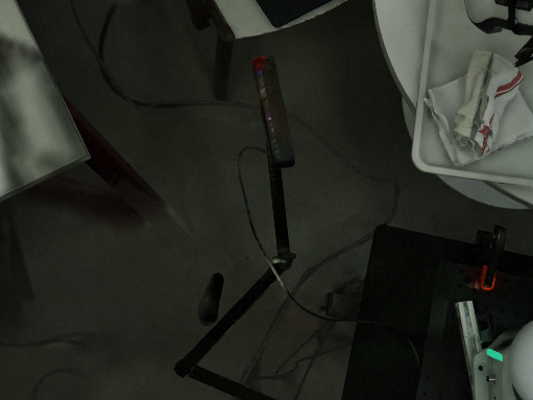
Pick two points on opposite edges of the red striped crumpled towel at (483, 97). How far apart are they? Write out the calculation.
Actual span ~ 16.4 cm
Opposite edges: (462, 146), (501, 57)
Apparent span = sqrt((501 - 462)**2 + (146 - 57)**2) = 97 px
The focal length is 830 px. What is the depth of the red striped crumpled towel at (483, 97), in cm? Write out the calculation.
Depth = focal length * actual span / apparent span = 830 * 16.4 / 97 = 140.3 cm
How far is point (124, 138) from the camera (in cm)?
219.0
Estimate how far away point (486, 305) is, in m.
1.374
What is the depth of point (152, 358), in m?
2.058
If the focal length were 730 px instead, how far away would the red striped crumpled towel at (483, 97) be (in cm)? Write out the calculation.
Depth = focal length * actual span / apparent span = 730 * 16.4 / 97 = 123.4 cm
